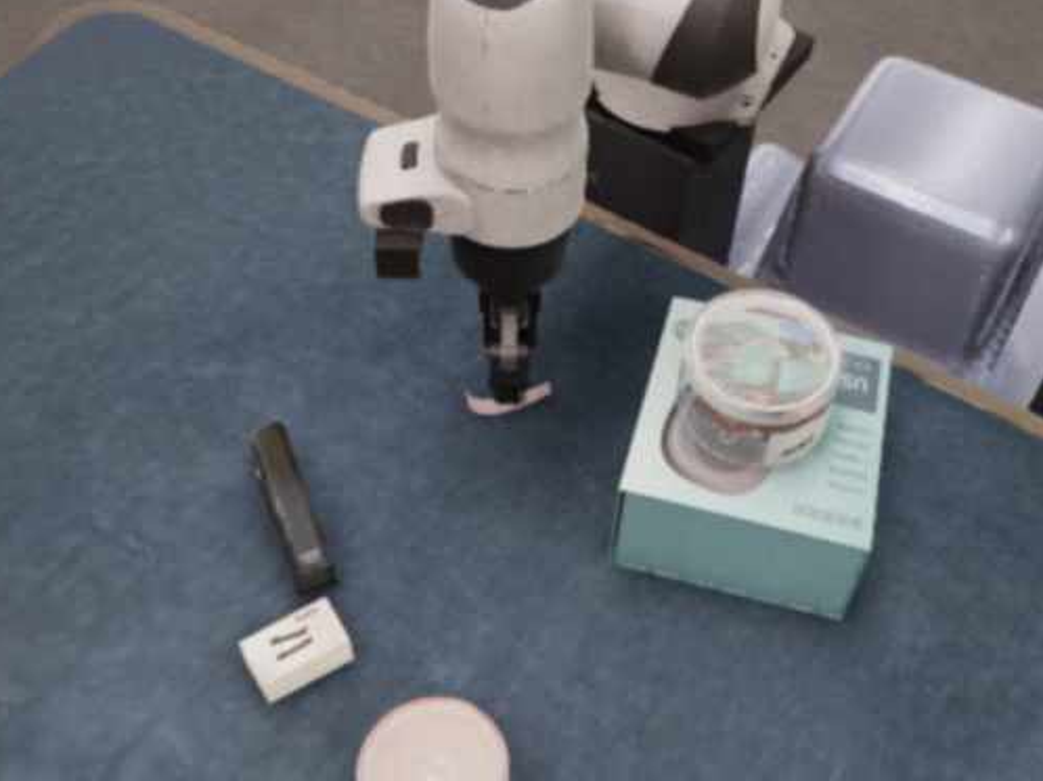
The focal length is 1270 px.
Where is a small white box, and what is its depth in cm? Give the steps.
Position in the image: (281, 645)
Endpoints: (252, 674), (342, 626)
Apparent size = √((342 - 252)² + (674 - 626)²) = 102 px
Real size ≈ 6.1 cm
Depth = focal length · real size / apparent size = 1270 · 6.1 / 102 = 76.0 cm
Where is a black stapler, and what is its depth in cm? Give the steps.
Position in the image: (290, 530)
Endpoints: (262, 427), (320, 590)
Apparent size = √((320 - 262)² + (590 - 427)²) = 173 px
Real size ≈ 11.9 cm
Depth = focal length · real size / apparent size = 1270 · 11.9 / 173 = 87.4 cm
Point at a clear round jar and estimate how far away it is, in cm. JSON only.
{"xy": [767, 449], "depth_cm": 81.5}
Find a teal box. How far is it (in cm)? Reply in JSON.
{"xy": [669, 505], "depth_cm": 82.3}
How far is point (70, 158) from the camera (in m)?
1.110
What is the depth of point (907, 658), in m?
0.860
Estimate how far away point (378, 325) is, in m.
1.013
